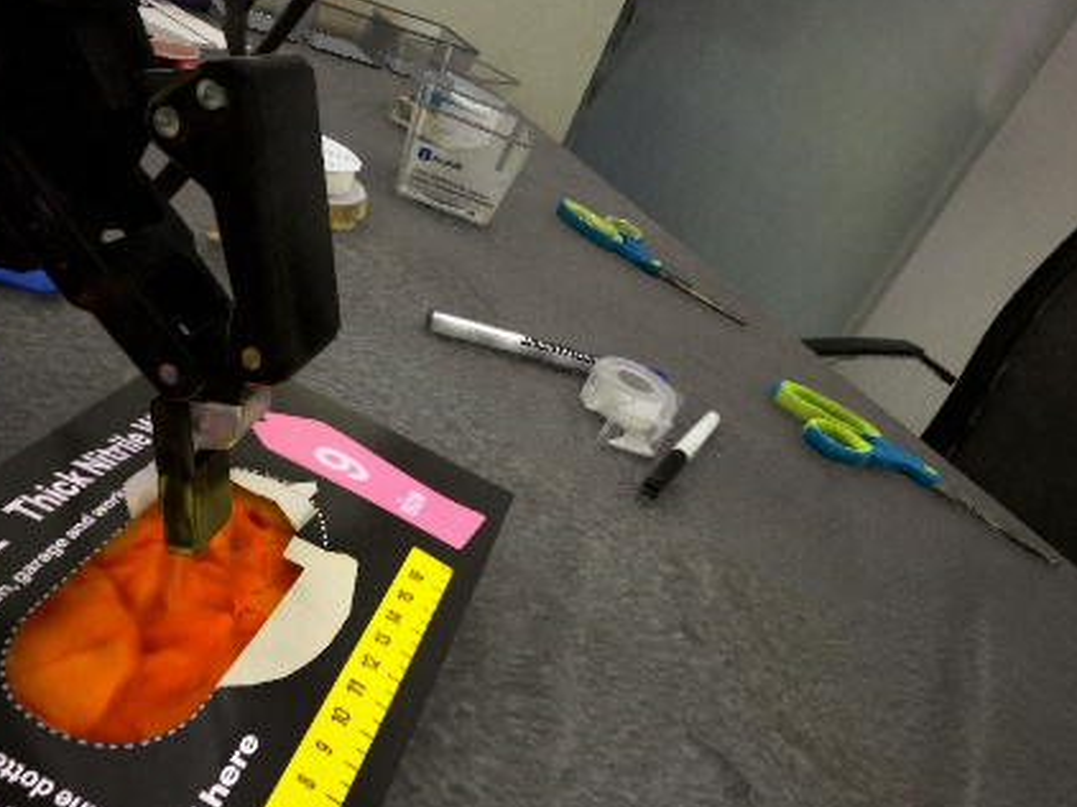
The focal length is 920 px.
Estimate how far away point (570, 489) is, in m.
0.458
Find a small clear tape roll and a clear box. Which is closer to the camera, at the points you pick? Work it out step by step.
Small clear tape roll: pixel (634, 412), depth ≈ 50.2 cm
Clear box: pixel (475, 164), depth ≈ 72.1 cm
Comparison: 50.2 < 72.1
Answer: small clear tape roll
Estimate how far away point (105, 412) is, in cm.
28.0
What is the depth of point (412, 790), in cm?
27.6
